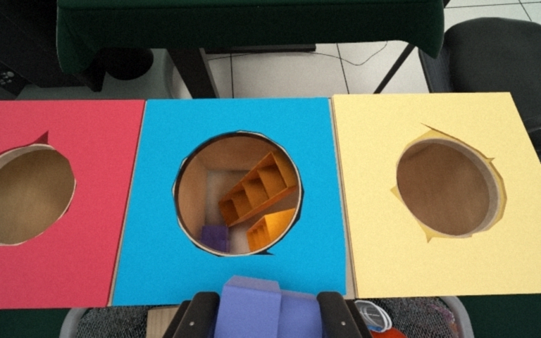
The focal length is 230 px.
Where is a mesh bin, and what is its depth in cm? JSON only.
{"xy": [456, 312], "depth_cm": 18.4}
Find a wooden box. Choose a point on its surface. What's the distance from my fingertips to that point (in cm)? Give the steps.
Where the fingertips would meet: pixel (268, 308), depth ≈ 9.0 cm
Wooden box: pixel (401, 174), depth ≈ 28.2 cm
Ahead = object depth - fingertip depth = 28.2 - 9.0 = 19.2 cm
Right of the fingertips ≈ 16.4 cm
Down from the fingertips ≈ -4.9 cm
Distance = sqrt(ahead^2 + right^2 + down^2) = sqrt(19.2^2 + 16.4^2 + (-4.9)^2) = 25.7 cm
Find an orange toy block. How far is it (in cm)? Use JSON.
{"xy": [268, 172], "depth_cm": 19.6}
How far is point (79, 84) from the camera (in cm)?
95.3
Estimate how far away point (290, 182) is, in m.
0.162
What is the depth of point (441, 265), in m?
0.126
